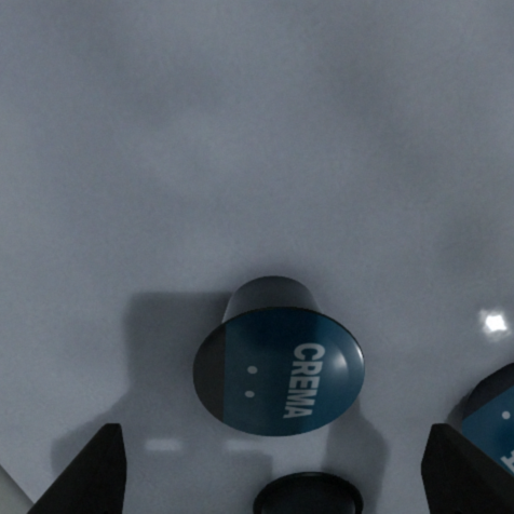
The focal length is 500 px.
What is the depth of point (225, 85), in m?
0.11
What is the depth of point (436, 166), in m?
0.12
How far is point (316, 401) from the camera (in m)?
0.12
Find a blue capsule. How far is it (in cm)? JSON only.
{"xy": [266, 322], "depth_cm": 10.5}
